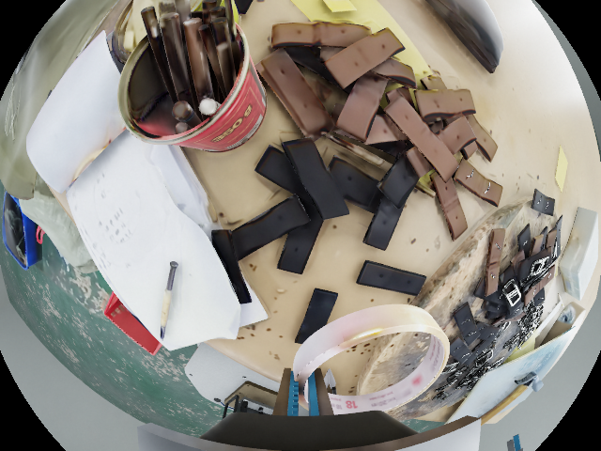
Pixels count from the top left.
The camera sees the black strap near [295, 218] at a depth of 0.146 m.
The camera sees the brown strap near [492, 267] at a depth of 0.151 m.
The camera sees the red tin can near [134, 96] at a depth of 0.078 m.
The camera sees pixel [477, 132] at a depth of 0.138 m.
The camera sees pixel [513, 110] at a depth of 0.135 m.
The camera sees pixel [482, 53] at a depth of 0.109 m.
